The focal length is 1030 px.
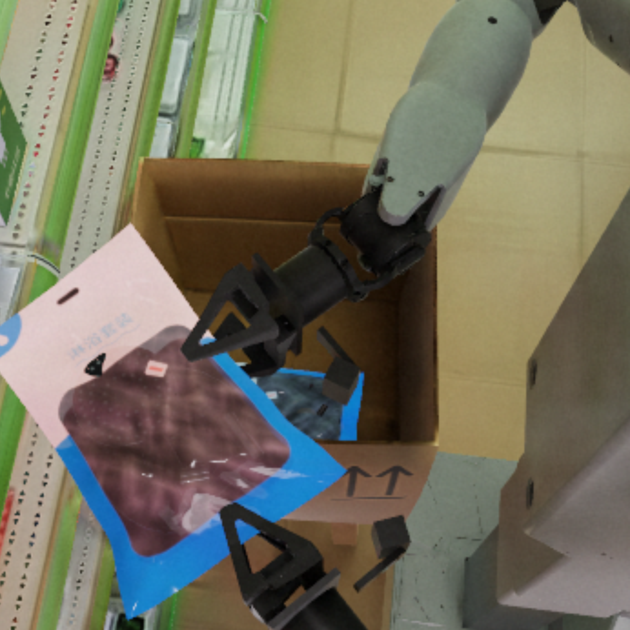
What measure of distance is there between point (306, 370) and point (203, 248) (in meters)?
0.275

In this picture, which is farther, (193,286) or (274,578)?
(193,286)

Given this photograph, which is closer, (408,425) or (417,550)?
(408,425)

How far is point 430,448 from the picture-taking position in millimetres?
1269

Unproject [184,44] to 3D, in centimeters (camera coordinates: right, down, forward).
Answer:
(-24.6, -51.0, 192.7)

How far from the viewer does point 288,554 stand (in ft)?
2.606

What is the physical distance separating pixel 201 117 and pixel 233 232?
73.4cm

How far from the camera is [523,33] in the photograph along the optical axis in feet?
3.493

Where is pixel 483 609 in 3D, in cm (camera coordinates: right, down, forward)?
(26.5, 46.3, 163.4)

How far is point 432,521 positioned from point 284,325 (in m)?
1.081

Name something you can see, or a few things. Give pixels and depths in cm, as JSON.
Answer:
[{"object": "plastic packet", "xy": [111, 326], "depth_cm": 89.6}]

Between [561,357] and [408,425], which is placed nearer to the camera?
[561,357]

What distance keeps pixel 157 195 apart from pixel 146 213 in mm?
72

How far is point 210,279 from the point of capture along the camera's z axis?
1.788 metres

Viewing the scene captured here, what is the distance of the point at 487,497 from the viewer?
74.74 inches

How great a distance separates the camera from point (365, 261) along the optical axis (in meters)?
0.925

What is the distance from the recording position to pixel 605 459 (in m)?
0.750

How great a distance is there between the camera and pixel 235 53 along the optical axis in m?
2.374
